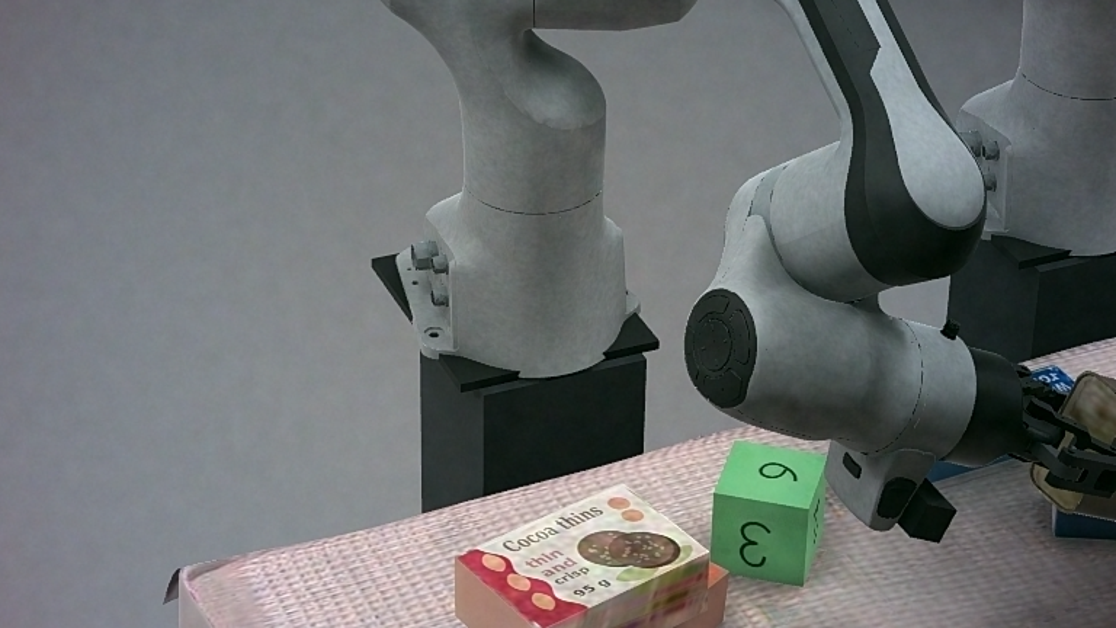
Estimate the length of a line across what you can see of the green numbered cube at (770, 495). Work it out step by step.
True size ≈ 9.6 cm
Opposite edges: (757, 578), (778, 447)
Size in the image = √((778 − 757)² + (578 − 447)²) = 133 px
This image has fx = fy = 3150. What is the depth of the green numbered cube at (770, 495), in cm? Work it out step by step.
Distance = focal length × true size / size in the image = 3150 × 9.6 / 133 = 227.4 cm
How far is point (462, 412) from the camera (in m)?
2.517
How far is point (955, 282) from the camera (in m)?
2.775
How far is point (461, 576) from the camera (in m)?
2.120
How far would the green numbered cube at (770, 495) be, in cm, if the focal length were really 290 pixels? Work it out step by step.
Distance = focal length × true size / size in the image = 290 × 9.6 / 133 = 20.9 cm
